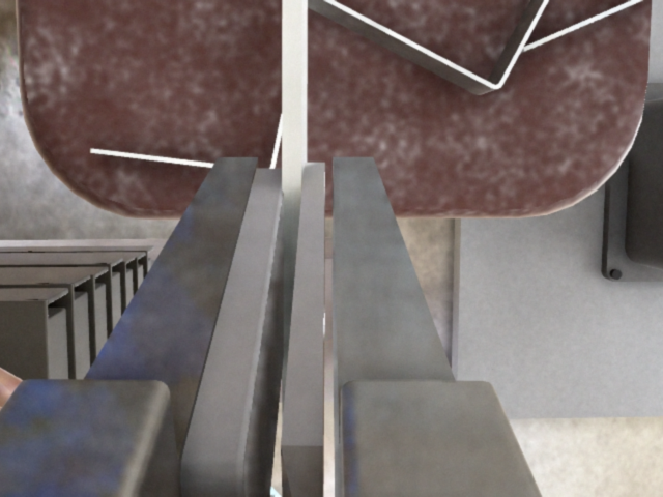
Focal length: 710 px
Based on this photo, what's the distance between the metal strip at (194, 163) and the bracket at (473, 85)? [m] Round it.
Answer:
From the metal strip at (194, 163) to the bracket at (473, 85) it is 0.13 meters.
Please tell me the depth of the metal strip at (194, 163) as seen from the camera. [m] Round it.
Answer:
The distance from the camera to the metal strip at (194, 163) is 0.31 meters.
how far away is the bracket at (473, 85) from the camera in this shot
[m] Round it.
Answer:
The z-distance from the camera to the bracket at (473, 85) is 0.31 meters.
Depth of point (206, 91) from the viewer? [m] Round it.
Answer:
Relative to the camera, point (206, 91) sits at a depth of 0.32 meters.
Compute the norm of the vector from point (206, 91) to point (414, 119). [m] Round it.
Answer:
The real-world distance between point (206, 91) and point (414, 119) is approximately 0.10 meters.
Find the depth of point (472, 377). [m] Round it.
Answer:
Point (472, 377) lies at roughly 0.73 meters from the camera.
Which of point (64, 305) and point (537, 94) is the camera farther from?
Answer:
Out of point (64, 305) and point (537, 94), the one further from the camera is point (64, 305).
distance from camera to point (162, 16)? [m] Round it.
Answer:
Relative to the camera, point (162, 16) sits at a depth of 0.32 meters.
